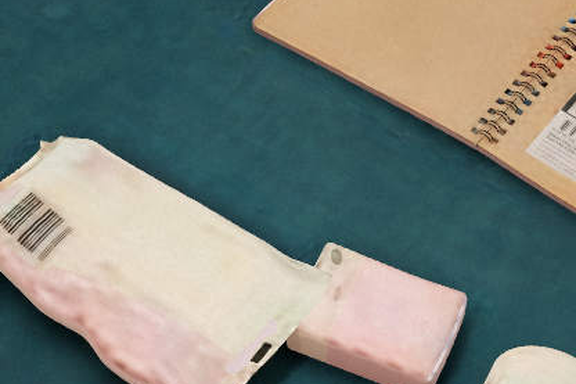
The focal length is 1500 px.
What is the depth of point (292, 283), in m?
0.713
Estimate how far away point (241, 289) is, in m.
0.700
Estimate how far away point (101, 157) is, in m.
0.740
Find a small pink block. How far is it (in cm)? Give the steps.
Pixel: (396, 350)
Opposite edges: (320, 299), (450, 349)
Size in pixels = sqrt((450 - 320)**2 + (349 - 299)**2) = 139 px
True size ~ 6.6 cm
Depth = focal length * true size / size in pixels = 1500 * 6.6 / 139 = 71.2 cm
